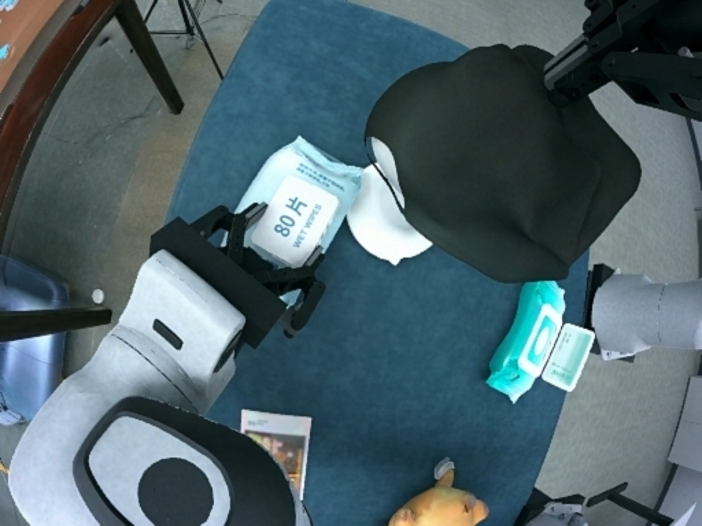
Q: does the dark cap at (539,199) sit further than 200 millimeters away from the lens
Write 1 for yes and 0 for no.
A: 0
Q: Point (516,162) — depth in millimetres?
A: 147 millimeters
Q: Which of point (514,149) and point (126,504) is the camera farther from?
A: point (514,149)
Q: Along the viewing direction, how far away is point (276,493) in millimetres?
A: 106 millimeters
